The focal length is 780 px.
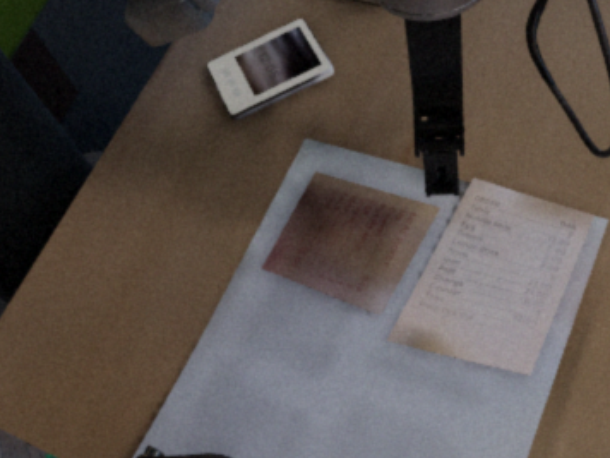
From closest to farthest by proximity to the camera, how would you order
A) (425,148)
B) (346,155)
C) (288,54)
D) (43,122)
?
(425,148) → (346,155) → (288,54) → (43,122)

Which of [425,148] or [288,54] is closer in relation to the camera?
[425,148]

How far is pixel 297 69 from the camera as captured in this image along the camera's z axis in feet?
1.960

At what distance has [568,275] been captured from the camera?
488 millimetres

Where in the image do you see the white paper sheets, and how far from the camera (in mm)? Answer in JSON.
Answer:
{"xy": [331, 426], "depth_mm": 474}

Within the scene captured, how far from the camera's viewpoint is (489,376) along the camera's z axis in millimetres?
472

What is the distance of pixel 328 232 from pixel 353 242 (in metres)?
0.019

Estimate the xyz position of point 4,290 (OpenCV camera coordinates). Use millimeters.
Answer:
(-304, 63, 762)

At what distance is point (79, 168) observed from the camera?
2.427ft

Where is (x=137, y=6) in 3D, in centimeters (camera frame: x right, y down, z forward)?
(-8.3, -11.2, 37.8)

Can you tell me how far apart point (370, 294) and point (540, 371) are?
10.7 cm

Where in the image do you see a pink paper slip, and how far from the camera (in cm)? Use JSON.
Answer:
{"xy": [333, 249], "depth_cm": 52.5}

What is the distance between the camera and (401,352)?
487 mm

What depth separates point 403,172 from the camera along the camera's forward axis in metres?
0.545

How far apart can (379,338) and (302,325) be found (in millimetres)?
50

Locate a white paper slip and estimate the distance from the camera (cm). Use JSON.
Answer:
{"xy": [472, 285], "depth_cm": 49.6}

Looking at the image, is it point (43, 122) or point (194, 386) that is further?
point (43, 122)

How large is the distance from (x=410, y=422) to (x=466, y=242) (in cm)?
12.0

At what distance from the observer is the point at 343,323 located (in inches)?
19.78

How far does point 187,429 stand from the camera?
1.594ft

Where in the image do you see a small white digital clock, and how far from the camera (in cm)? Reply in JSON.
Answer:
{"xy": [290, 57], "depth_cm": 60.4}
